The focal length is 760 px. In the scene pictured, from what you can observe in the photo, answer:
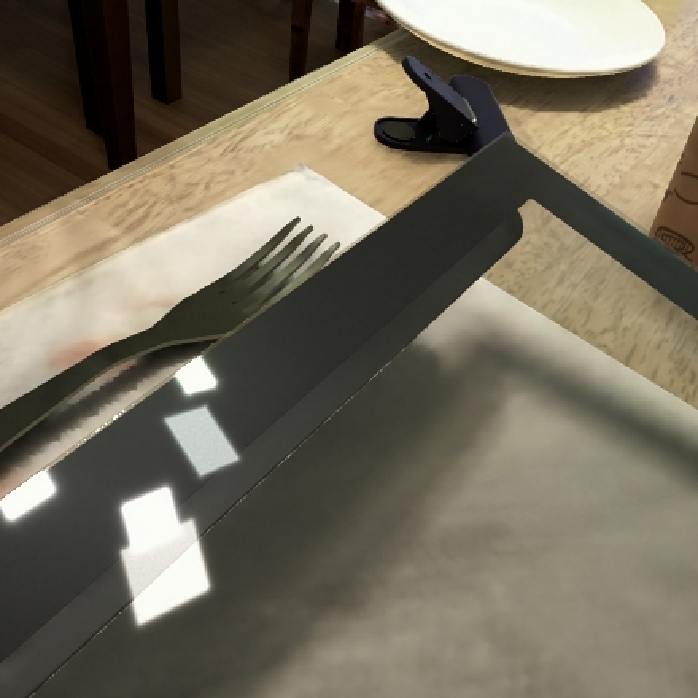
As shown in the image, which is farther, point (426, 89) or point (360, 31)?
point (360, 31)

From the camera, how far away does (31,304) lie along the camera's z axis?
24.7cm

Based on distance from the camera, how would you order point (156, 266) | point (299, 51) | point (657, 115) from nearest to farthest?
point (156, 266) < point (657, 115) < point (299, 51)

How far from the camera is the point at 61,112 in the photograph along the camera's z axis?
1974mm

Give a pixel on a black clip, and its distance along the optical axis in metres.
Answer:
[453,120], 0.331 metres

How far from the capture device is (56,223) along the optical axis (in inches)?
10.95

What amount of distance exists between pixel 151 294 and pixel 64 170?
5.598 feet

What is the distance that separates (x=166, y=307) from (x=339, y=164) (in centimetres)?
11.4

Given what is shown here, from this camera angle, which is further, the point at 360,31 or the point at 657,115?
the point at 360,31

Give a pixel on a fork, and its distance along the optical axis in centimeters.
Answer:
[207, 325], 24.3 centimeters

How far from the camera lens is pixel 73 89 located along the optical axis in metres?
2.057

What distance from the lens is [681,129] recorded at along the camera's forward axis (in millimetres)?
387

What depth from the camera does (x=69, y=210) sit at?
0.936 feet

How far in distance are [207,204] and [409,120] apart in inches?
4.45

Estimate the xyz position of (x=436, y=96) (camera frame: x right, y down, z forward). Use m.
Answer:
(0.037, -0.108, 0.322)

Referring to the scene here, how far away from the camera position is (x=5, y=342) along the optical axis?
0.235m

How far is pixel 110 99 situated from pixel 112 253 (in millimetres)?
1550

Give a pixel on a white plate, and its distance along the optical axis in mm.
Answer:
(523, 5), 465 mm

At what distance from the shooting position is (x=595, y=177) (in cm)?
34.5

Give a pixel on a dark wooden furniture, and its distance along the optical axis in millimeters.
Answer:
(112, 78), 1624 millimeters

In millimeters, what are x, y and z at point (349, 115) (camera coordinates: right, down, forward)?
(0, -111, 357)
